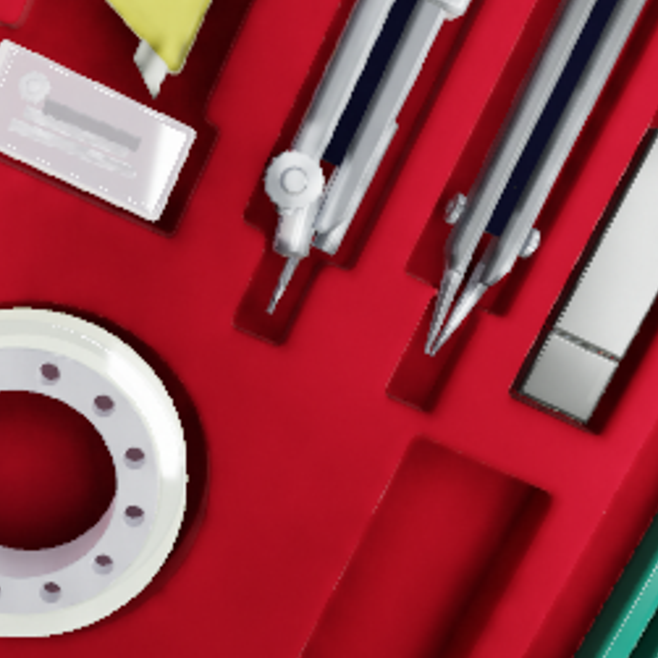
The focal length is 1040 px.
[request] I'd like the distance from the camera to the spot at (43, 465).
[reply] Around 14.4cm.
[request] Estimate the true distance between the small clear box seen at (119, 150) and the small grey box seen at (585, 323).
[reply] I get 6.5cm.
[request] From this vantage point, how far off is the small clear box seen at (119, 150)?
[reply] 12.9cm or so.
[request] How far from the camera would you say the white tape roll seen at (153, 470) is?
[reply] Looks like 13.5cm.
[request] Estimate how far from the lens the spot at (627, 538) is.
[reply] I'd estimate 15.7cm.
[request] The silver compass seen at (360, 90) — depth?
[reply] Maybe 13.3cm.
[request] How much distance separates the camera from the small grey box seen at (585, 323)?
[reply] About 14.2cm from the camera.
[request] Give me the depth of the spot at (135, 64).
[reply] 13.6cm or so.
